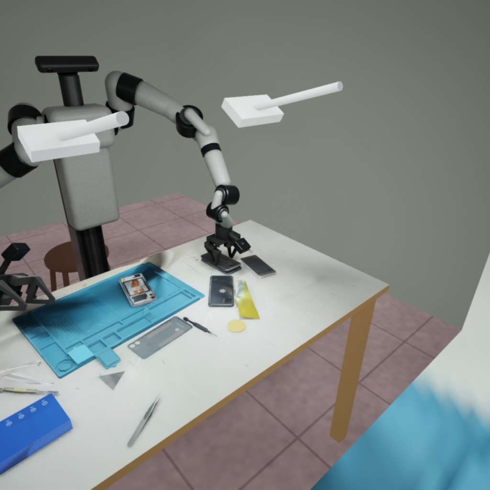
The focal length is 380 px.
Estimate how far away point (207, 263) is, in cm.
133.7
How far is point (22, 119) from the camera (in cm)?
111.1
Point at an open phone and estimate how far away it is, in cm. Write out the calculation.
Pixel: (139, 289)
Edges: (125, 295), (148, 284)
Size in pixels = √((148 - 125)² + (295 - 284)²) = 25 px
Physical size ≈ 8.1 cm
Depth = focal length × physical size / size in pixels = 380 × 8.1 / 25 = 123.1 cm
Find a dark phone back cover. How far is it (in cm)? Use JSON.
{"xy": [221, 260], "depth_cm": 131.8}
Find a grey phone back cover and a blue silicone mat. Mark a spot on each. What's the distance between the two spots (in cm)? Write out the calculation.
Grey phone back cover: at (174, 330), depth ≈ 102.6 cm
Blue silicone mat: at (44, 330), depth ≈ 100.7 cm
Gap in the image plane ≈ 34.2 cm
Depth gap = 102.6 - 100.7 = 1.9 cm
Straight-line distance = √(gap in the image plane² + depth gap²) = √(34.2² + 1.9²) = 34.3 cm
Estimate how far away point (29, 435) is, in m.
0.715
